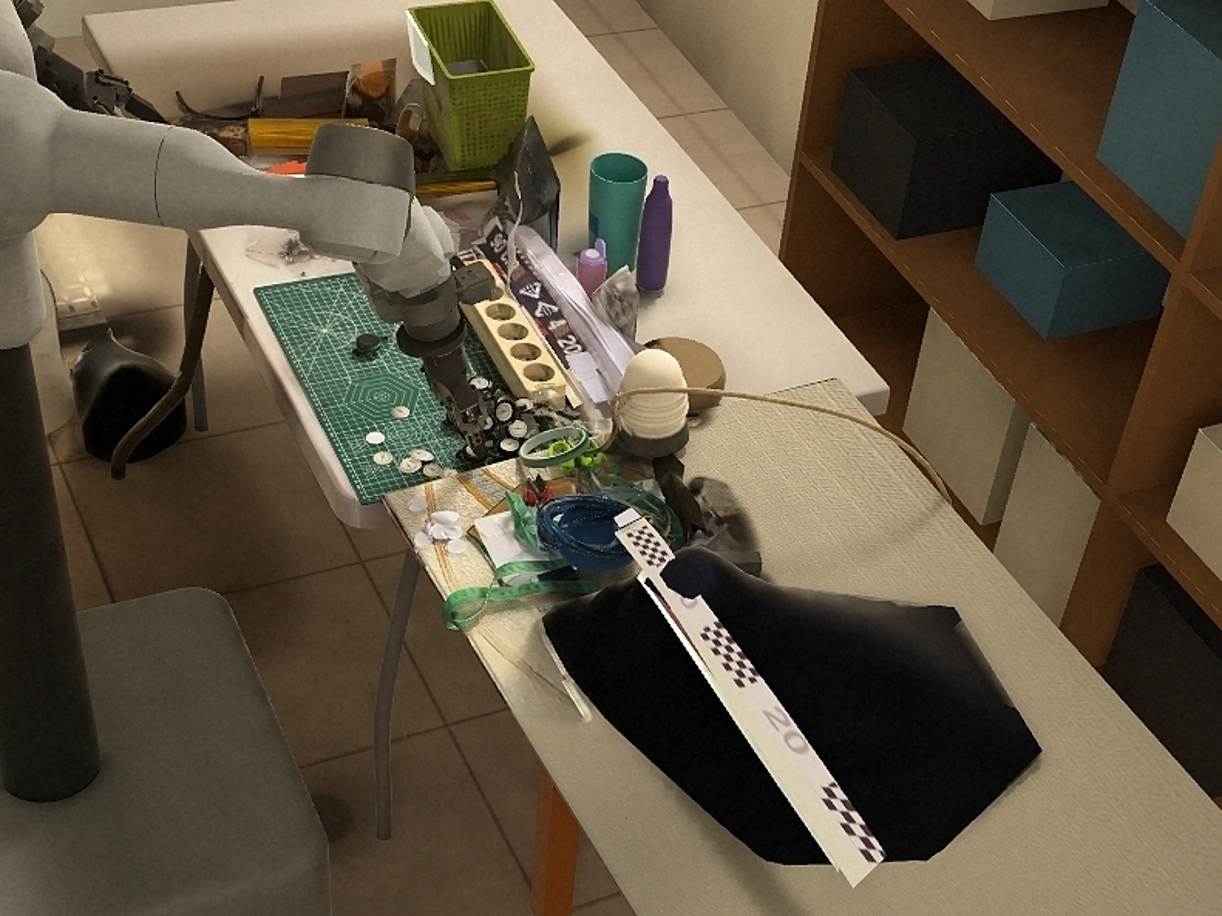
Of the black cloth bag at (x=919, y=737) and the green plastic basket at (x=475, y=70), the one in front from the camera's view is the black cloth bag.
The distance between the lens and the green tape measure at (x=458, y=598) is 2.06 meters.
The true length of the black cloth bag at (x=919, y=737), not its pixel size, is 0.49 meters.
